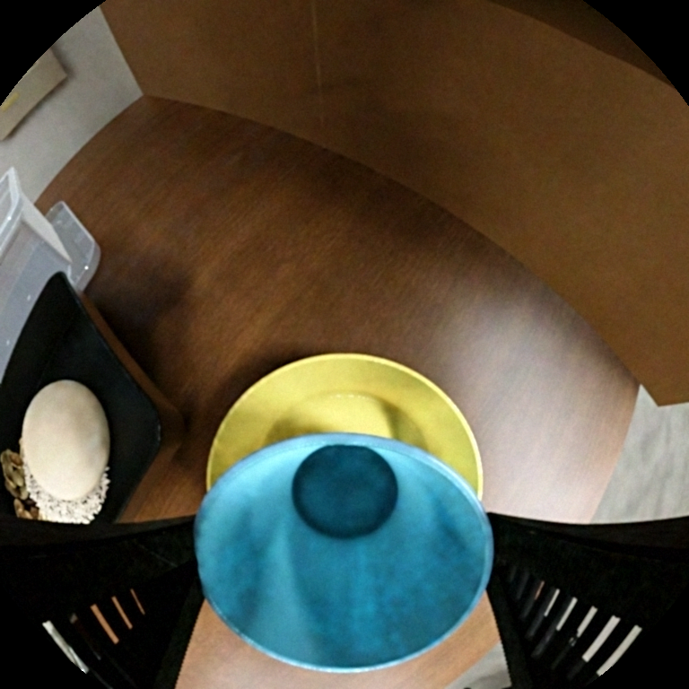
Operator: What's the camera depth reading for the blue cup at (330, 582)?
[a] 8.7 cm [b] 12.9 cm [c] 19.2 cm
Robot: [a]
Operator: Where along the depth axis is pixel (357, 318), counting from the camera?
[a] 24.8 cm [b] 17.4 cm
Robot: [b]
Operator: What's the distance from my viewpoint to pixel (578, 194)?
[a] 22.9 cm [b] 10.7 cm [c] 5.0 cm [d] 2.3 cm
Robot: [b]
Operator: How far is the blue cup at (330, 582) from the white rice at (81, 506)?
[a] 11.9 cm [b] 7.6 cm [c] 18.7 cm [d] 4.8 cm
Robot: [c]
Operator: Tell me the distance from the viewpoint to the white rice at (81, 506).
[a] 17.1 cm [b] 12.1 cm
Robot: [b]
Operator: Compare the depth of pixel (205, 118) and the cream oval disc at (49, 441). Which is farther?
[a] the cream oval disc at (49, 441) [b] pixel (205, 118)
Robot: [b]
Operator: Is it more than 40 cm from the camera to pixel (406, 332)?
[a] Yes [b] No
Robot: [b]
